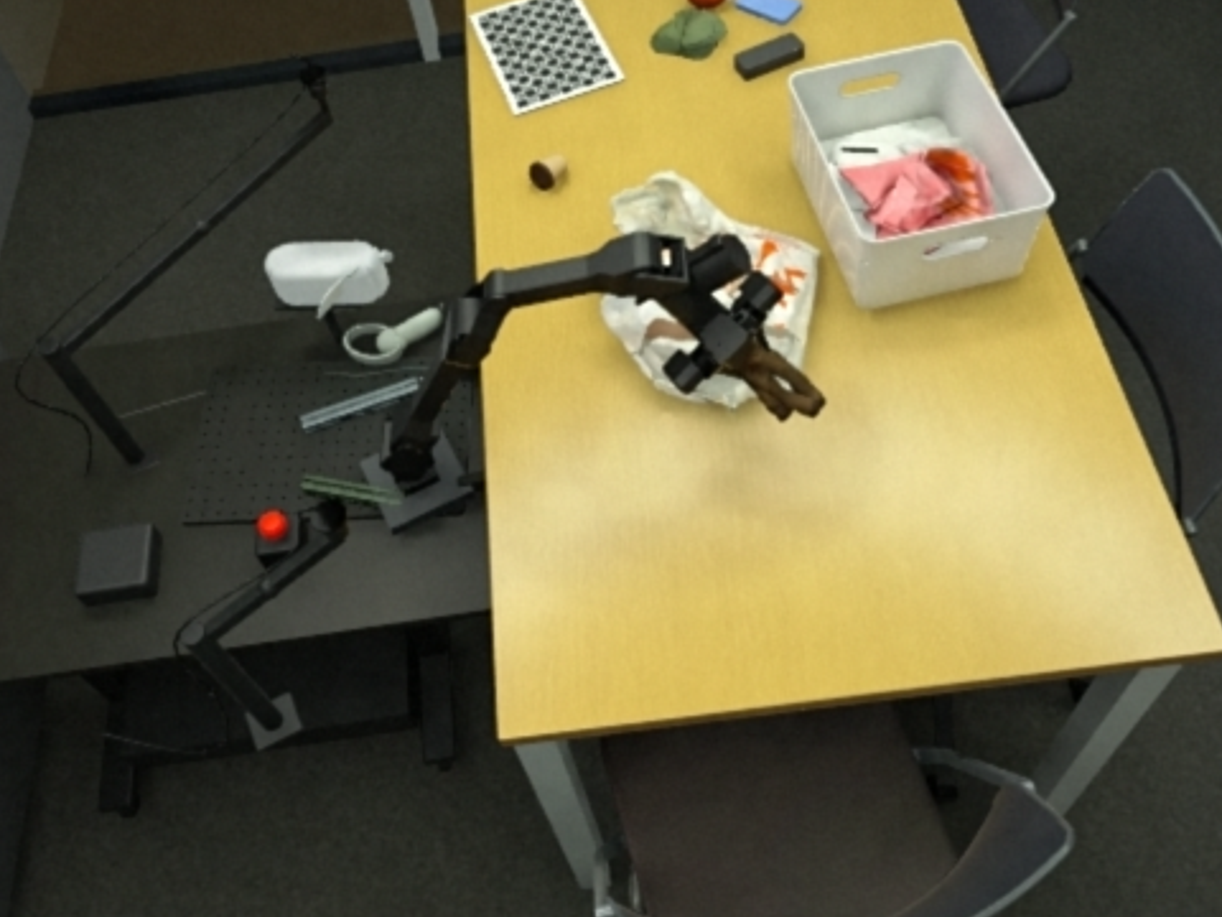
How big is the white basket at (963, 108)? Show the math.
Actual span: about 32.9 cm
Edges: (810, 196), (1025, 146)
Span in the image = sqrt((1025 - 810)^2 + (196 - 146)^2) = 221 px
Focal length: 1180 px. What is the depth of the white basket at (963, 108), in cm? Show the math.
Depth = focal length * actual span / span in the image = 1180 * 32.9 / 221 = 175.7 cm
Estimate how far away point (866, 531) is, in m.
1.607
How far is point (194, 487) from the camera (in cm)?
191.9
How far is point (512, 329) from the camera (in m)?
1.870
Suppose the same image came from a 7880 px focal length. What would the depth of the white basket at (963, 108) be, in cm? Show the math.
Depth = focal length * actual span / span in the image = 7880 * 32.9 / 221 = 1173.1 cm
